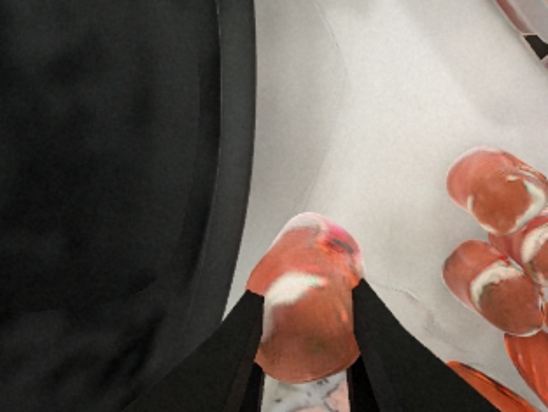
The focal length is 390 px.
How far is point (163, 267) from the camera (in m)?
0.205
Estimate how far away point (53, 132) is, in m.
0.193
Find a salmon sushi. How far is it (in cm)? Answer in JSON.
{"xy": [312, 349], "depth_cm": 9.4}
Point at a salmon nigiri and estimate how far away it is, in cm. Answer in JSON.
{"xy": [541, 362], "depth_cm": 18.8}
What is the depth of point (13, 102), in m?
0.191
